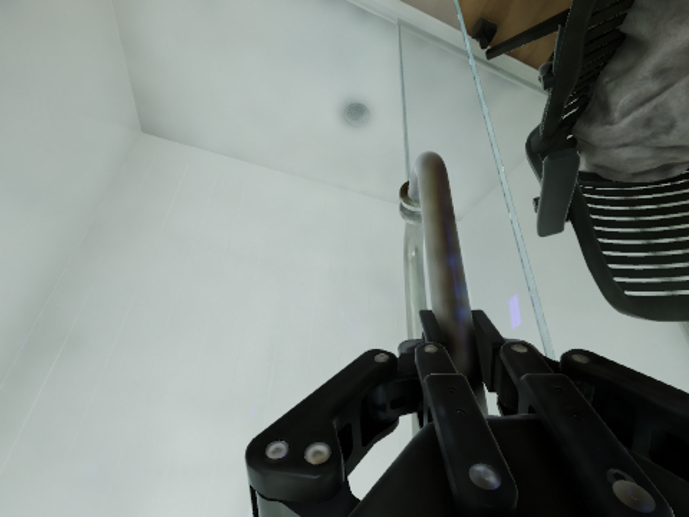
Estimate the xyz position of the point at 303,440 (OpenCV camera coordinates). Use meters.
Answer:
(-0.009, 0.044, 0.082)

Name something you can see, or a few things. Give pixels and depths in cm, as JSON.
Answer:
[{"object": "black office chair", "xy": [559, 168], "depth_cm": 50.0}]

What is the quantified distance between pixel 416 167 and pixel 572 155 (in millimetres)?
426

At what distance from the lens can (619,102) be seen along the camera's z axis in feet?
1.831

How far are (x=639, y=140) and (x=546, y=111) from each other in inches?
7.09

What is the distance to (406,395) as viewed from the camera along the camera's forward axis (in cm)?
11.4

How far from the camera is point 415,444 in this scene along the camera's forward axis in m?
0.081

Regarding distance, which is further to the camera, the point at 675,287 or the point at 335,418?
the point at 675,287

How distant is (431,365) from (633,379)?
0.198ft

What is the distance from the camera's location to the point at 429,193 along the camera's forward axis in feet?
0.607

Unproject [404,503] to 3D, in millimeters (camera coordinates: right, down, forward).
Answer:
(13, 50, 66)

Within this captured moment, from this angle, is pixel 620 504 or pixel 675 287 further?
pixel 675 287

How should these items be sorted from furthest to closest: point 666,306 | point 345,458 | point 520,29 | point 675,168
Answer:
point 520,29, point 675,168, point 666,306, point 345,458

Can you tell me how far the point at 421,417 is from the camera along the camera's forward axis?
0.385ft

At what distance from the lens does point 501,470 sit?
0.063 m

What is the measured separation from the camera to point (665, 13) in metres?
0.462

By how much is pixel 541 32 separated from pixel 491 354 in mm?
1074

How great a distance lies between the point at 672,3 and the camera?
1.473 ft
